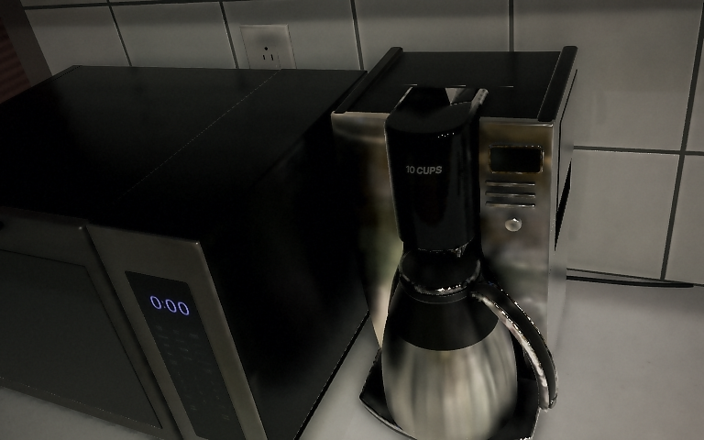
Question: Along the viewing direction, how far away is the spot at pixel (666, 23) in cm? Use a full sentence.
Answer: The distance between the lens and the spot at pixel (666, 23) is 68.7 centimetres.

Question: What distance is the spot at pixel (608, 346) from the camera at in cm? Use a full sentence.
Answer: The camera sees the spot at pixel (608, 346) at a depth of 79.2 centimetres.

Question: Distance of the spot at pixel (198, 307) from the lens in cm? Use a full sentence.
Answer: The depth of the spot at pixel (198, 307) is 56.9 centimetres.

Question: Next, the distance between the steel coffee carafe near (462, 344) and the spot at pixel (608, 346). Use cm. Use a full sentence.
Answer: The distance from the steel coffee carafe near (462, 344) to the spot at pixel (608, 346) is 26.9 centimetres.

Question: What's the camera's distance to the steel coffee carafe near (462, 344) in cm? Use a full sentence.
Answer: The scene depth at the steel coffee carafe near (462, 344) is 62.9 centimetres.

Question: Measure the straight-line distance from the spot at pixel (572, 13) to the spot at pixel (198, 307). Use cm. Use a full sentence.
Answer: A straight line from the spot at pixel (572, 13) to the spot at pixel (198, 307) would be 52.1 centimetres long.

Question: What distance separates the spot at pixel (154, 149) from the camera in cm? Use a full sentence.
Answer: From the lens, the spot at pixel (154, 149) is about 68.1 centimetres away.

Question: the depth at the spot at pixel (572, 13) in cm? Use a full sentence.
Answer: Along the camera's viewing axis, the spot at pixel (572, 13) is 71.8 centimetres out.

